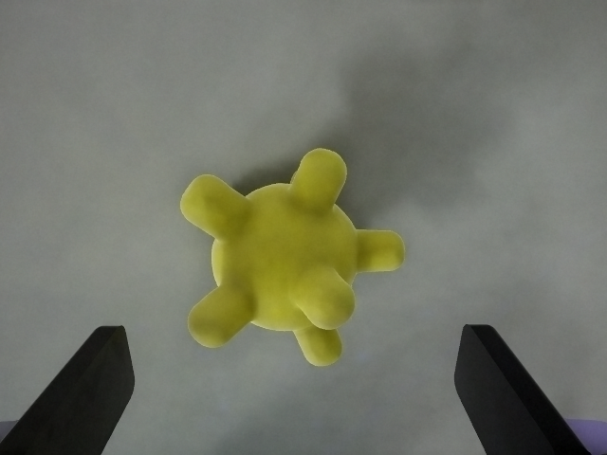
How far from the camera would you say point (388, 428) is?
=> Around 219 mm.
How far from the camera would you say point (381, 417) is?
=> Around 215 mm.
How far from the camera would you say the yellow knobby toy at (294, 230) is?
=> Around 111 mm.
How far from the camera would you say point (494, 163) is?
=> Around 168 mm.
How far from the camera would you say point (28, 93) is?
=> Around 132 mm.
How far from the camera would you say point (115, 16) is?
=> Around 128 mm.
